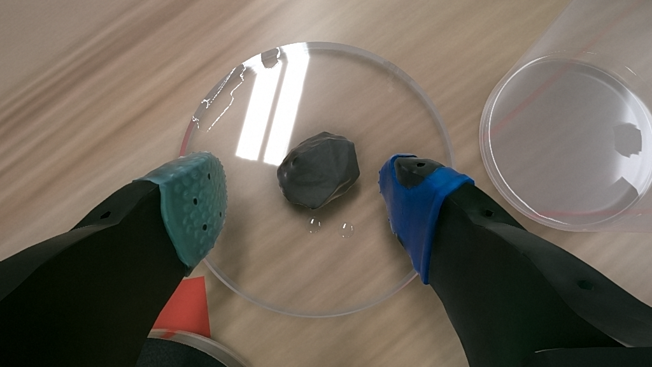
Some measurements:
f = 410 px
How far off is the grey mineral at [337, 170] from whoever took this picture? Use m. Leave out the unit. Answer: 0.123
what depth is point [60, 85] at
Use m. Leave out the unit. Answer: 0.146
Estimate depth: point [160, 228]. Use m. Leave out the unit. Answer: 0.095
From where this photo was taken, how far away is point [448, 67]? Use m. Leave out the unit. Answer: 0.145
How far does point [148, 195] lie from the point of view of this shot? Use m. Leave out the unit. Answer: 0.087
What's the depth of point [180, 247] in this frame? Use m. Leave out the unit. Answer: 0.100
